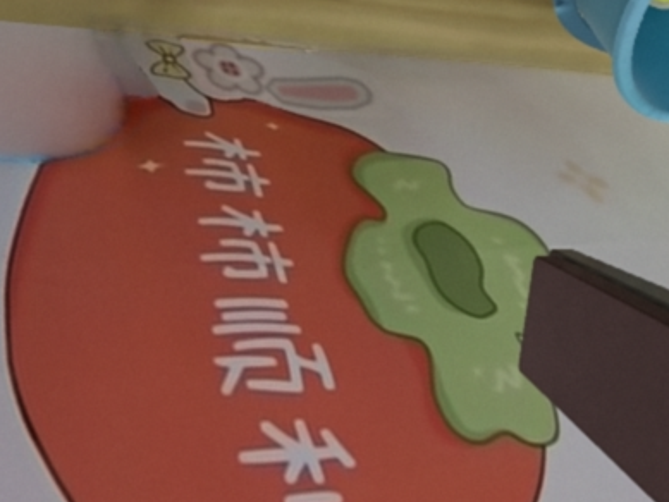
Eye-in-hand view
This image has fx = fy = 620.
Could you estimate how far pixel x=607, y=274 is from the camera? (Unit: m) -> ~0.088 metres
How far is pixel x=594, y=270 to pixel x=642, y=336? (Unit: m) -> ~0.017 metres
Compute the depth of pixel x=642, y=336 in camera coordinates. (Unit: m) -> ~0.075 metres
